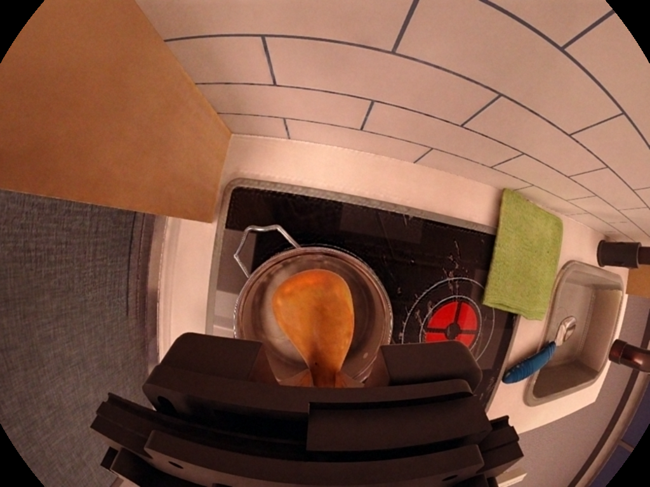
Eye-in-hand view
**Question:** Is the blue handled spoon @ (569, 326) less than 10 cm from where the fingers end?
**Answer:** no

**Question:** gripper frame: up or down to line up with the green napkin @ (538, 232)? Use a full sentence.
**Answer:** For pointing at the green napkin @ (538, 232), the required vertical shift in the gripper's frame is up.

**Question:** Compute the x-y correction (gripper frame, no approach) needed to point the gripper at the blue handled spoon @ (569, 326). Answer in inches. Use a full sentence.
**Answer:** To center the blue handled spoon @ (569, 326) on the tool axis, the gripper moves 11.6 in to the right and 1.4 in down.

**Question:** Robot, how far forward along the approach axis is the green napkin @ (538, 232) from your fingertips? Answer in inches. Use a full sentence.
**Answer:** The remaining forward travel before the fingers are even with the green napkin @ (538, 232) is 2.8 in.

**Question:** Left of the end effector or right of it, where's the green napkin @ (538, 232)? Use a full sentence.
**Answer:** To grasp the green napkin @ (538, 232), the jaws have to slide right.

